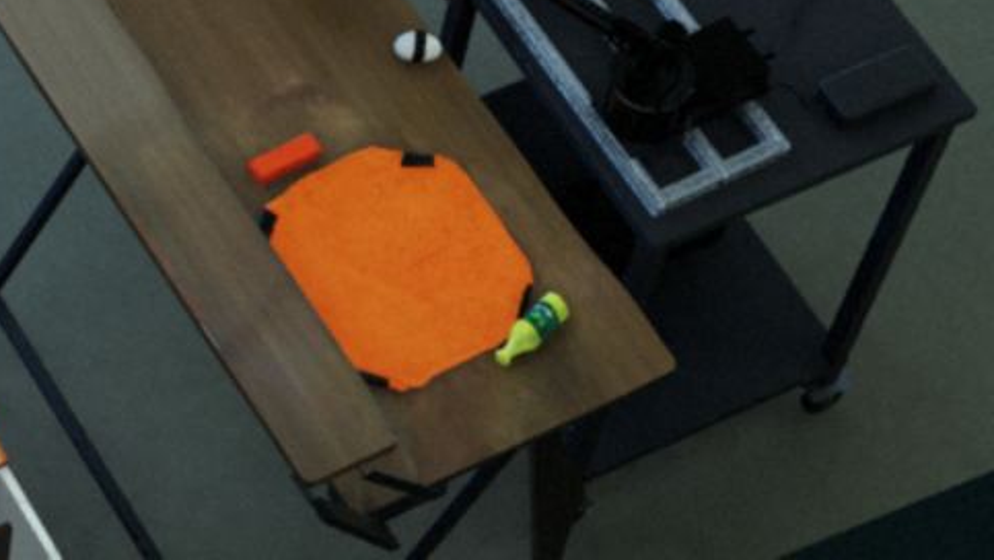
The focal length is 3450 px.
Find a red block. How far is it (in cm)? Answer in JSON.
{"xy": [287, 155], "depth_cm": 399.3}
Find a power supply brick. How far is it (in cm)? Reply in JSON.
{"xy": [914, 83], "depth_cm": 410.3}
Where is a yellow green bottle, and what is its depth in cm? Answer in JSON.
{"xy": [536, 320], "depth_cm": 386.6}
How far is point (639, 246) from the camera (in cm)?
402.5
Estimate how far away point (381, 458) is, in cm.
377.7
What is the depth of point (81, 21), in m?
3.94
